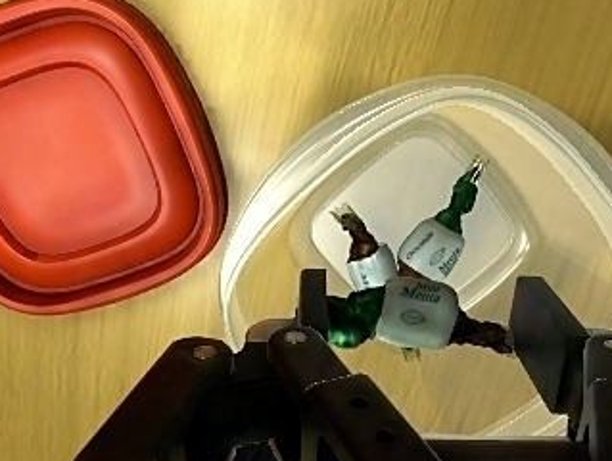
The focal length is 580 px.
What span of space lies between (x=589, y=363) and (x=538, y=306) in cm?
3.4

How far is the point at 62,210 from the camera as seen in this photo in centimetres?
22.6

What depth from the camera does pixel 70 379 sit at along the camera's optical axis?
261 mm

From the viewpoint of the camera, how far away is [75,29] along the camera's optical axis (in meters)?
0.203

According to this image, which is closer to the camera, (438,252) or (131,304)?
(438,252)

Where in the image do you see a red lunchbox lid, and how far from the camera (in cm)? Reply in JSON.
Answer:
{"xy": [110, 210], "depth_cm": 22.5}

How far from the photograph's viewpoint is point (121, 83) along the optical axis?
0.206 m

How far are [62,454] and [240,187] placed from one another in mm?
159

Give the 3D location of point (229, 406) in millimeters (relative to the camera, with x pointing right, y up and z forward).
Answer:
(-15, -35, 116)

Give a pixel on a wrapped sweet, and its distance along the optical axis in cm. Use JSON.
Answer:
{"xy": [444, 250], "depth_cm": 21.2}

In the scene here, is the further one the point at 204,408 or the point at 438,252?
the point at 438,252

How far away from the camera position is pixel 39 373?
0.261 metres

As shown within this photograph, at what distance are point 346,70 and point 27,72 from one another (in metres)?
0.112

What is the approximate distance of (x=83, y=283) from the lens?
0.780 feet

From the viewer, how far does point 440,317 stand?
0.529 feet

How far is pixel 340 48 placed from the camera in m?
0.208

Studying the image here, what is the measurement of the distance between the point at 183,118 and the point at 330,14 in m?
0.063

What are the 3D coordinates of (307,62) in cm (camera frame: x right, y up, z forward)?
(0.1, 6.1, 21.0)

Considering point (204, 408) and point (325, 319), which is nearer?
point (204, 408)
